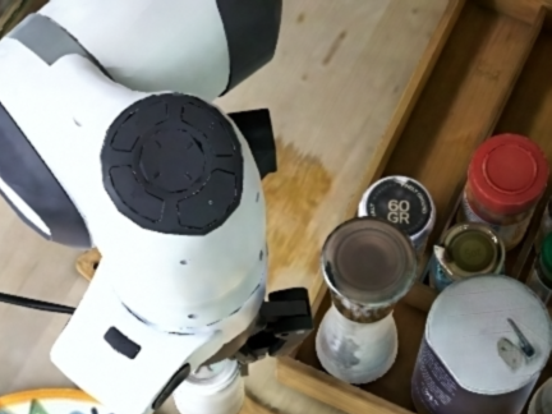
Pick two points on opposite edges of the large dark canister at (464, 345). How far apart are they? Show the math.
True span ≈ 8.2 cm
Edge pixels: (425, 328), (537, 378)
Span in the image = √((537 - 425)² + (378 - 328)²) = 123 px
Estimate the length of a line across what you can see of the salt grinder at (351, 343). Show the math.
True span ≈ 6.1 cm
Edge pixels: (315, 339), (397, 349)
Span in the image = √((397 - 315)² + (349 - 339)²) = 83 px
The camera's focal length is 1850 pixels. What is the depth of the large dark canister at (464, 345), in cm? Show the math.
Depth = focal length · true span / span in the image = 1850 · 8.2 / 123 = 123.3 cm
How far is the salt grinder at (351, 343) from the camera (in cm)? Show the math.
Depth = focal length · true span / span in the image = 1850 · 6.1 / 83 = 136.0 cm
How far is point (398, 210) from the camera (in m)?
1.347
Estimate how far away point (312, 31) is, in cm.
150.3
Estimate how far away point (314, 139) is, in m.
1.470
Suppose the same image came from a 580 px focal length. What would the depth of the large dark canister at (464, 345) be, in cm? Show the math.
Depth = focal length · true span / span in the image = 580 · 8.2 / 123 = 38.7 cm
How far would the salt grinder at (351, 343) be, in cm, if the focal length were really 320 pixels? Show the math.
Depth = focal length · true span / span in the image = 320 · 6.1 / 83 = 23.5 cm
